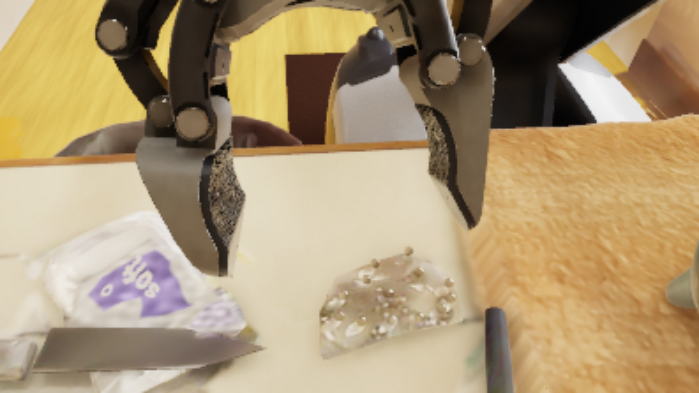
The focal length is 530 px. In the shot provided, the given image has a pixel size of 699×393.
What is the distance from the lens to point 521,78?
98.6 cm

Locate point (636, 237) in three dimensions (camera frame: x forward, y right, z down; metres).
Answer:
(0.312, 0.158, 0.022)

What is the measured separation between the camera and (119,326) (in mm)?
255

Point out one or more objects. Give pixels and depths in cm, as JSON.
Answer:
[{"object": "knife", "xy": [90, 344], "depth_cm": 24.2}]

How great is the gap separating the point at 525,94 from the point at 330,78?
806 millimetres

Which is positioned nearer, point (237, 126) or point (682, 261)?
point (682, 261)

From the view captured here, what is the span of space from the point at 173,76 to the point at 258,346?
0.159m

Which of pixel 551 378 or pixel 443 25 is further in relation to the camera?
pixel 551 378

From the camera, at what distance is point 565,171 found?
13.48 inches

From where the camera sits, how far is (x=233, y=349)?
24.6 centimetres

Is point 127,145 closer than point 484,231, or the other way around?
point 484,231

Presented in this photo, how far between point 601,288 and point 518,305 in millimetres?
47

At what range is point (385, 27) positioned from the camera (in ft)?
0.513

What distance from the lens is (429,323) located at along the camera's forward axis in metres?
0.269

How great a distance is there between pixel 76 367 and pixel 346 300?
5.13 inches

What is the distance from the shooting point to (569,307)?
0.274 meters

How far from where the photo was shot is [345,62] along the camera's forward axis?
114.2 centimetres

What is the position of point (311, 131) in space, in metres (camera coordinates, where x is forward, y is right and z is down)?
(1.498, -0.110, -0.186)
